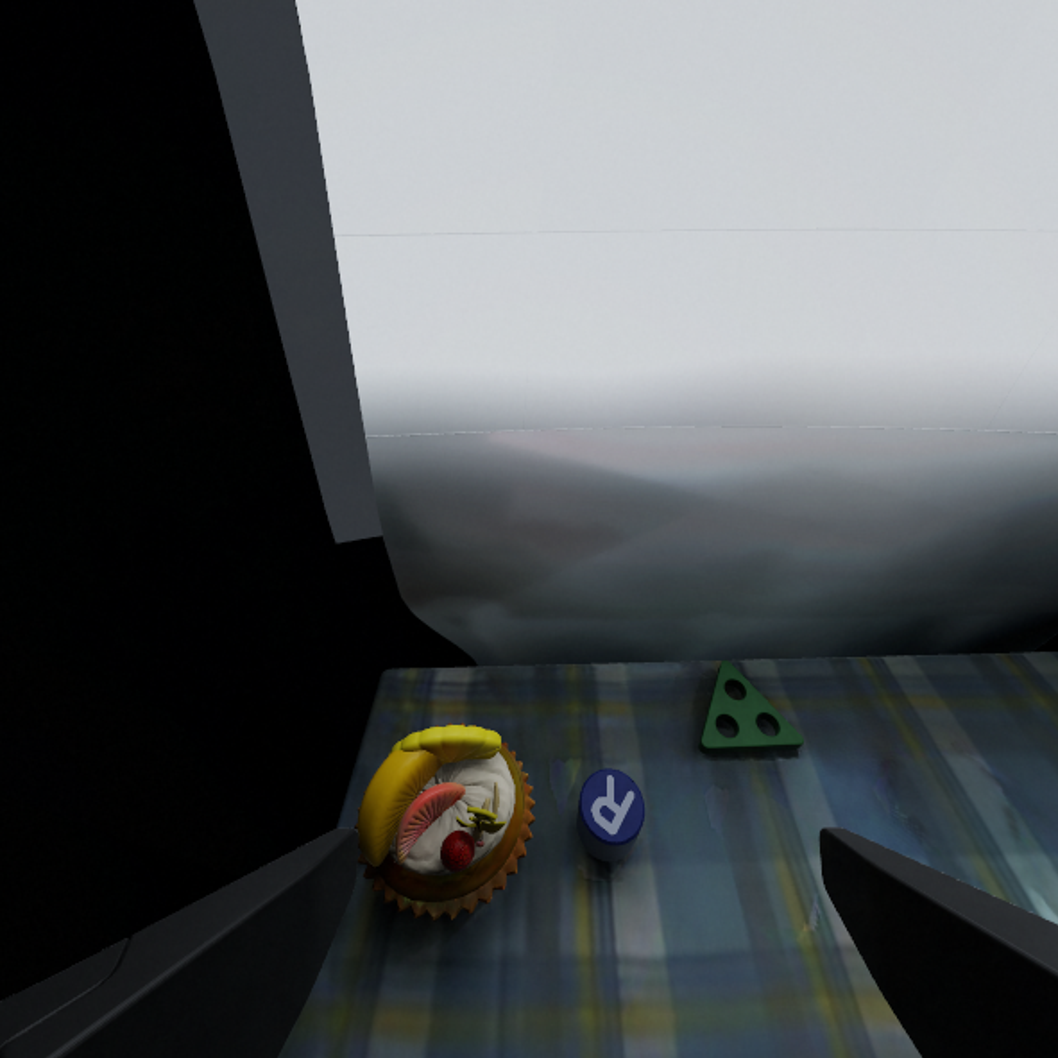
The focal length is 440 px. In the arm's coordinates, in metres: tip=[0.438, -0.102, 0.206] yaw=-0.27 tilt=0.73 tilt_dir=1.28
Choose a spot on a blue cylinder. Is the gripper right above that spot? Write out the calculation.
Blue cylinder: pixel (614, 810)
Going straight down, the gripper lands at: (569, 945)
Error right in the image ≈ 0.019 m
Error up in the image ≈ 0.039 m
Image right, in the arm's axes = (cos(yaw), sin(yaw)) = (cos(-0.27), sin(-0.27)) = (0.964, -0.267)
Image up, in the arm's axes = (-sin(yaw), cos(yaw)) = (0.267, 0.964)
Move = error right * image right + error up * image up = 0.019 * (0.964, -0.267) + 0.039 * (0.267, 0.964) = (0.029, 0.033) m
New position = tip + move = (0.438, -0.102) + (0.029, 0.033) = (0.467, -0.069) m
Length of the move = sqrt(0.029^2 + 0.033^2) = 0.044 m
Lined up (within 0.02 m)? 0.044 >= 0.02, so no
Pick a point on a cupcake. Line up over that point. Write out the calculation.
Cupcake: pixel (480, 804)
Going straight down, the gripper lands at: (569, 945)
Error right in the image ≈ -0.034 m
Error up in the image ≈ 0.034 m
Image right, in the arm's axes = (cos(yaw), sin(yaw)) = (cos(-0.27), sin(-0.27)) = (0.964, -0.267)
Image up, in the arm's axes = (-sin(yaw), cos(yaw)) = (0.267, 0.964)
Move = error right * image right + error up * image up = -0.034 * (0.964, -0.267) + 0.034 * (0.267, 0.964) = (-0.024, 0.042) m
New position = tip + move = (0.438, -0.102) + (-0.024, 0.042) = (0.414, -0.060) m
Length of the move = sqrt((-0.024)^2 + 0.042^2) = 0.048 m
Lined up already (within 0.02 m)? 0.048 >= 0.02, so no
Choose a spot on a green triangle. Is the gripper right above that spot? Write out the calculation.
Green triangle: pixel (745, 727)
Going straight down, the gripper lands at: (569, 945)
Error right in the image ≈ 0.095 m
Error up in the image ≈ 0.080 m
Image right, in the arm's axes = (cos(yaw), sin(yaw)) = (cos(-0.27), sin(-0.27)) = (0.964, -0.267)
Image up, in the arm's axes = (-sin(yaw), cos(yaw)) = (0.267, 0.964)
Move = error right * image right + error up * image up = 0.095 * (0.964, -0.267) + 0.080 * (0.267, 0.964) = (0.113, 0.052) m
New position = tip + move = (0.438, -0.102) + (0.113, 0.052) = (0.551, -0.050) m
Length of the move = sqrt(0.113^2 + 0.052^2) = 0.124 m
Lined up (within 0.02 m)? 0.124 >= 0.02, so no
